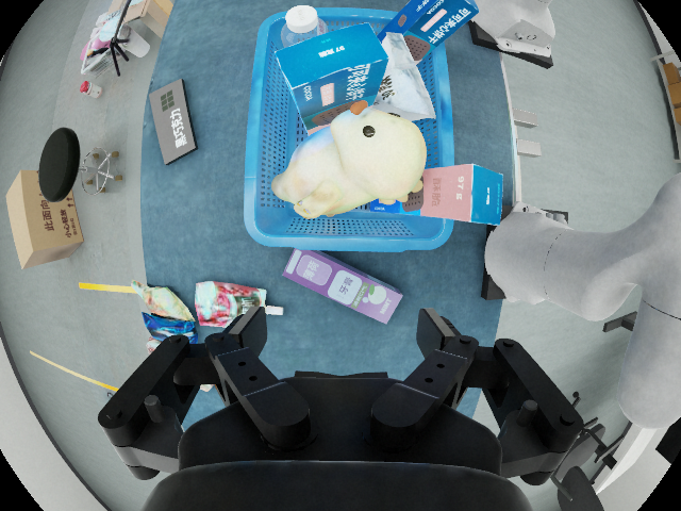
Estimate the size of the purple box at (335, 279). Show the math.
Actual span ≈ 18.2 cm
Opposite edges: (290, 257), (394, 308)
Span in pixels = sqrt((394 - 290)^2 + (308 - 257)^2) = 116 px
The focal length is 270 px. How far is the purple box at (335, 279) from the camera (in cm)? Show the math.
Depth = focal length * actual span / span in pixels = 270 * 18.2 / 116 = 42.4 cm
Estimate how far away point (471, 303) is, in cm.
45.8
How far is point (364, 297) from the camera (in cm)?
41.4
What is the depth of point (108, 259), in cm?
117.2
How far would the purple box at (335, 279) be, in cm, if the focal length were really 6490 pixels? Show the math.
Depth = focal length * actual span / span in pixels = 6490 * 18.2 / 116 = 1018.3 cm
